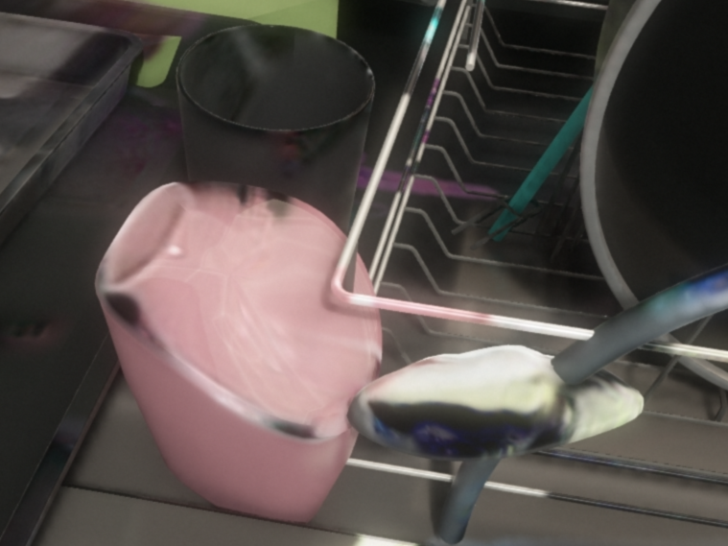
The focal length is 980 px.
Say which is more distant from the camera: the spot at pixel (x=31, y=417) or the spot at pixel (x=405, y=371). The spot at pixel (x=31, y=417)
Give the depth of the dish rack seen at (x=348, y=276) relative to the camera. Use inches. 13 in
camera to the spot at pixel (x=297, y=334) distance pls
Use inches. 12 in
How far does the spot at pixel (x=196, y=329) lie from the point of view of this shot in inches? 12 in
